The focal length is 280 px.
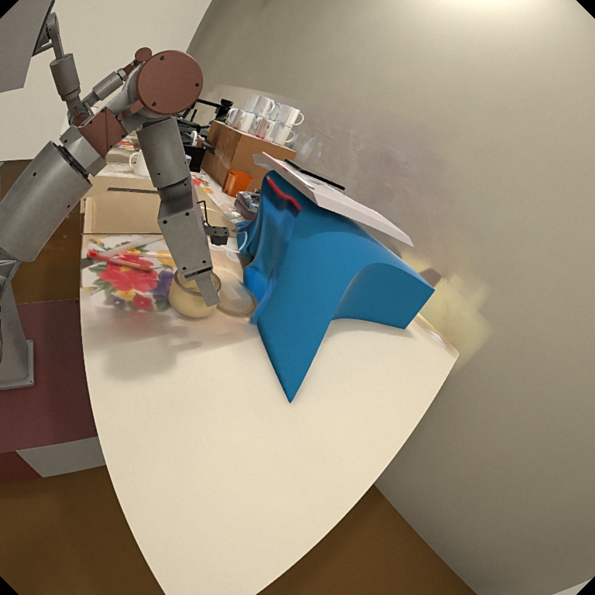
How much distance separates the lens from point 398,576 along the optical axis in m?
0.729

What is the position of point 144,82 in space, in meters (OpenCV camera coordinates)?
(-0.131, -0.184, 0.165)

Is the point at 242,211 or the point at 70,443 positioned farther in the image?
the point at 242,211

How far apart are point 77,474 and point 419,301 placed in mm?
1270

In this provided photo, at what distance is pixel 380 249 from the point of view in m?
0.655

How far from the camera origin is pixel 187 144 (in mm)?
1061

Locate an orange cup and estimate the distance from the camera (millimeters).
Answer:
(232, 187), 1051 millimeters

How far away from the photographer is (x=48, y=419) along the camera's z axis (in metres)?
0.507

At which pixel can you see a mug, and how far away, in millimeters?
(287, 115), 1063 millimeters

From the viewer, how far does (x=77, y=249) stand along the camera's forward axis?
1475 mm

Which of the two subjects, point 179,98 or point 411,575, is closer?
point 179,98

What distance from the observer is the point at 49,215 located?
0.183 metres

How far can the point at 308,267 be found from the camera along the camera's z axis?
551 mm

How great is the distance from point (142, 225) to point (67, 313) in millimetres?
541

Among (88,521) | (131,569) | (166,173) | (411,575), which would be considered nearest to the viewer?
(166,173)

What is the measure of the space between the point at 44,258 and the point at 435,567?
2.785 metres

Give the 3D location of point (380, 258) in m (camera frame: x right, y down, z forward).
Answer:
(0.188, -0.089, 0.617)

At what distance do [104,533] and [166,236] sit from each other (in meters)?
0.993

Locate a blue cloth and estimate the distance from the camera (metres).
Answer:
(330,254), 0.567 metres

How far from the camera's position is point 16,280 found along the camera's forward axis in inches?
40.57
